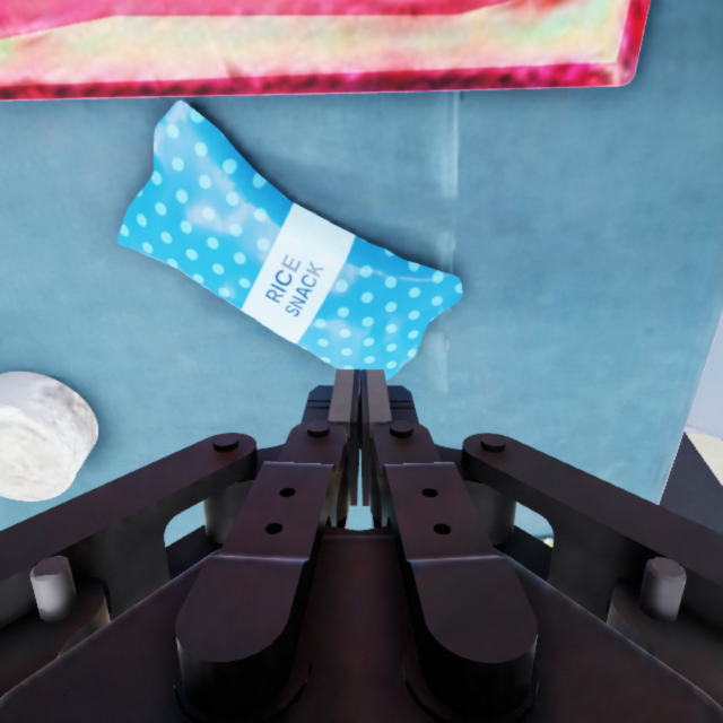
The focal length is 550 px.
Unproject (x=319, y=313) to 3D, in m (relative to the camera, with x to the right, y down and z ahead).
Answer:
(-0.017, -0.019, 0.215)

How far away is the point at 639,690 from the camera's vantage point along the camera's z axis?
6.0 centimetres

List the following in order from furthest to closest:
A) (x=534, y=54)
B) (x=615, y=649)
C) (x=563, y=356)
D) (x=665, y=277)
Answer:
(x=563, y=356), (x=665, y=277), (x=534, y=54), (x=615, y=649)

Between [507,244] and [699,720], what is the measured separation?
0.181 meters

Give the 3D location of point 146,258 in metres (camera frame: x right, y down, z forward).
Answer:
(-0.088, -0.042, 0.224)

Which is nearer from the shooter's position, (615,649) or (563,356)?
(615,649)

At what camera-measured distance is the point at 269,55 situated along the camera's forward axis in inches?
6.95

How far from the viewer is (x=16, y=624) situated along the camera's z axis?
0.251ft

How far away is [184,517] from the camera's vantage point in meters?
0.312

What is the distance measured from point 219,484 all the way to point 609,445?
0.745 ft

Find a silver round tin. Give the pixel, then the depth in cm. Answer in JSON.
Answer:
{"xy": [70, 425], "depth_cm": 25.3}

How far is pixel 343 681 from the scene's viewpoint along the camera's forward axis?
0.061 m

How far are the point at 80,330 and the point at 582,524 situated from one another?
0.228 m

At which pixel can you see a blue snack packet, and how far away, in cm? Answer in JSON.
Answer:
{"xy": [312, 258], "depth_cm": 20.6}

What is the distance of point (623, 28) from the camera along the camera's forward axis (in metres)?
0.169

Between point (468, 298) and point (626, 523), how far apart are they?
6.02 inches

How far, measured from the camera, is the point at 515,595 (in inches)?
2.42

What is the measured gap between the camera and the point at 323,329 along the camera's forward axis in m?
0.220

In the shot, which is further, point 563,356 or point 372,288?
point 563,356
